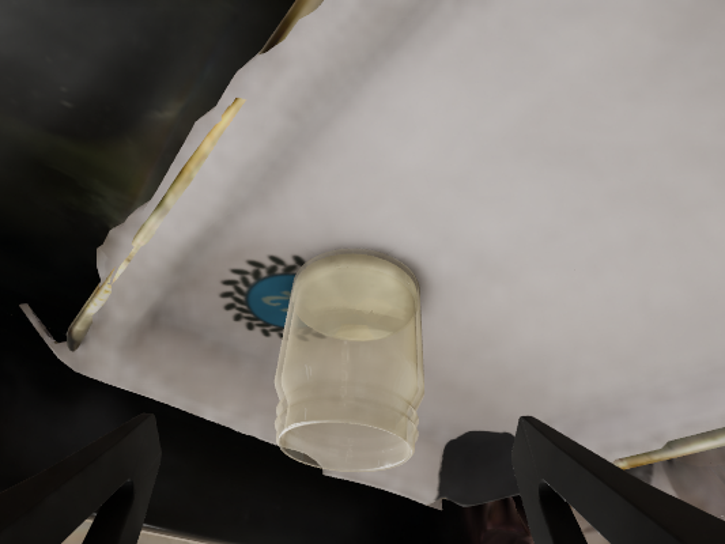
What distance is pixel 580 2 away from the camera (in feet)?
0.414

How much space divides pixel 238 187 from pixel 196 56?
5.1 centimetres

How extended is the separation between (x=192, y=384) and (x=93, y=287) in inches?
3.24

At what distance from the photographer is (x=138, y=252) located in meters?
0.160

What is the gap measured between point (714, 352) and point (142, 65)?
0.996 ft

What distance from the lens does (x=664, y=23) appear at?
0.130m

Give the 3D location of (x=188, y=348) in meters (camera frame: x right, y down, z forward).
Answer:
(-0.096, 0.042, 0.248)

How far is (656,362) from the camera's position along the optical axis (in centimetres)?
26.0

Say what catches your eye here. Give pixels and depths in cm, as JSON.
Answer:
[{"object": "tray", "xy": [169, 200], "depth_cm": 14.2}]

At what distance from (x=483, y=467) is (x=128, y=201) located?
305 mm

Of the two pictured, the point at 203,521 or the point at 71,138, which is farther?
the point at 203,521

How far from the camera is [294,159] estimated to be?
0.166 meters

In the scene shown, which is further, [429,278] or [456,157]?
[429,278]

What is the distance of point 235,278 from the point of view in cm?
22.0

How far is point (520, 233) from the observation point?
19.1 cm

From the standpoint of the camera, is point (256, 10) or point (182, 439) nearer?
point (256, 10)

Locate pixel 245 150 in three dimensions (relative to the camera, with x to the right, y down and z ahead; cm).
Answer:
(-3.3, -3.4, 12.7)

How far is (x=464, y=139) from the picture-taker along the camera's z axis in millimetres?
159
